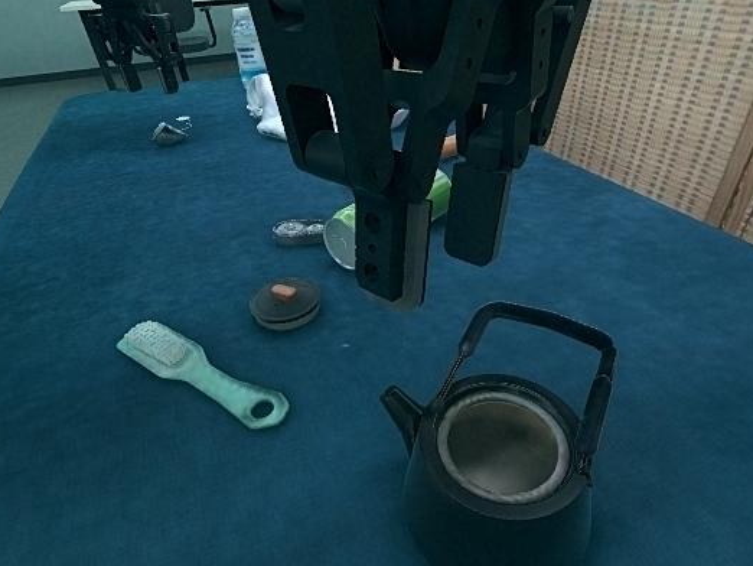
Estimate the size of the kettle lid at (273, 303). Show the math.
Physical size ~ 5.7 cm
Opposite edges: (249, 303), (318, 303)
Size in the image = 318 - 249 = 69 px
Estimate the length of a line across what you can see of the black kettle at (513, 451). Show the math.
Physical size ~ 9.2 cm
Opposite edges: (399, 434), (591, 464)
Size in the image = sqrt((591 - 399)**2 + (464 - 434)**2) = 194 px
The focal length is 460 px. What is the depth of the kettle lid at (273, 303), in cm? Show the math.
Depth = focal length * physical size / size in the image = 460 * 5.7 / 69 = 38.0 cm
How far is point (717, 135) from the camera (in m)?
0.736
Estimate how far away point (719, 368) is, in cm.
31.4
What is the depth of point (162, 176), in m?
0.639
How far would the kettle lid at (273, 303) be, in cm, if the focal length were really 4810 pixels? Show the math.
Depth = focal length * physical size / size in the image = 4810 * 5.7 / 69 = 397.3 cm
